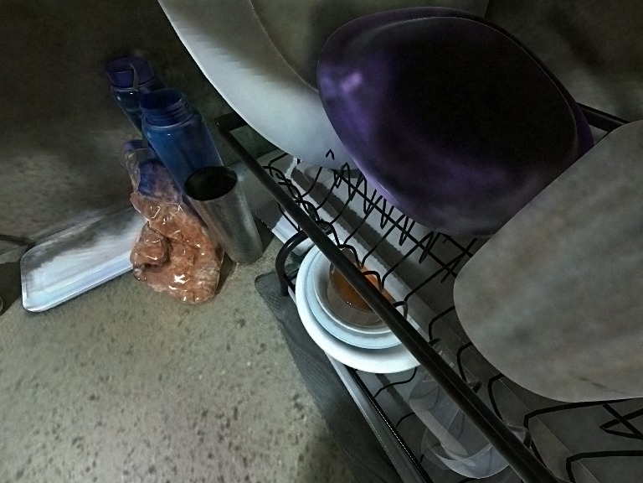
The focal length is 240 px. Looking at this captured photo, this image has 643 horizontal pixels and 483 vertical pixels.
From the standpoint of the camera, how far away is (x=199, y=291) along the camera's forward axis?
439 mm

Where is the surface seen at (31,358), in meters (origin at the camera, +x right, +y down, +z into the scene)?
(-0.484, 0.195, 0.402)

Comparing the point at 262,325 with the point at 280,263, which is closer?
the point at 280,263

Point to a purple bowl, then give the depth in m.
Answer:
(488,134), 0.146 m

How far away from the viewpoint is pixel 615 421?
119 millimetres

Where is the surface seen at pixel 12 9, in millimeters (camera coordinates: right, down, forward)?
(-428, -321, 334)

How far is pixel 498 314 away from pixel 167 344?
47.9cm

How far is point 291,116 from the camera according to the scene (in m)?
0.165

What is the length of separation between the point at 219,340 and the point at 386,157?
0.410m

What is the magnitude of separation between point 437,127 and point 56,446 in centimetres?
59.6

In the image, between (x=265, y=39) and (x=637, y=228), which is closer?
(x=637, y=228)

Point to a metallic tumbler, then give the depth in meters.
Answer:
[222,189], 0.418 meters

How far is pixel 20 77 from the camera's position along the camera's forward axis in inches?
14.83

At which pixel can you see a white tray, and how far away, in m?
[84,267], 0.477 m

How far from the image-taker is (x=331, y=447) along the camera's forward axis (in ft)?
1.087

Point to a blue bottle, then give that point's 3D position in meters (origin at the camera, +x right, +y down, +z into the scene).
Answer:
[176, 150], at (-0.208, -0.130, 0.345)

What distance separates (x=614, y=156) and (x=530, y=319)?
0.060 meters

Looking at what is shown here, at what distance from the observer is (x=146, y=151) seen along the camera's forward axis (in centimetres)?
40.2

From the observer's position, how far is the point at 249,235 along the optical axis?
43.8cm

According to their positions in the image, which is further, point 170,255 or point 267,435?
point 170,255

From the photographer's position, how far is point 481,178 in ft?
0.438
